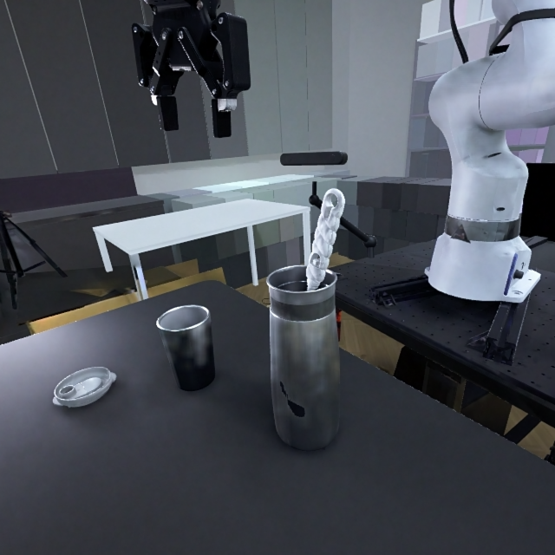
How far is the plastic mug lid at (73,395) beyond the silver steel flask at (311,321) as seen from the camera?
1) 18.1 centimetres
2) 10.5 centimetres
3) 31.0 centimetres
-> 1) 18.1 centimetres
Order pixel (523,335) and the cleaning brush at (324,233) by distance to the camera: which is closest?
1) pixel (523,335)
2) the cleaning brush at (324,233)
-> 2) the cleaning brush at (324,233)
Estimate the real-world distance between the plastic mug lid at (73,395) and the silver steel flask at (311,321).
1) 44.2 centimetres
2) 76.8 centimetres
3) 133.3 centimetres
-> 1) 44.2 centimetres
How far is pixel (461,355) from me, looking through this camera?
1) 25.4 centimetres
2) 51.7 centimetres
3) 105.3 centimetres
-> 2) 51.7 centimetres
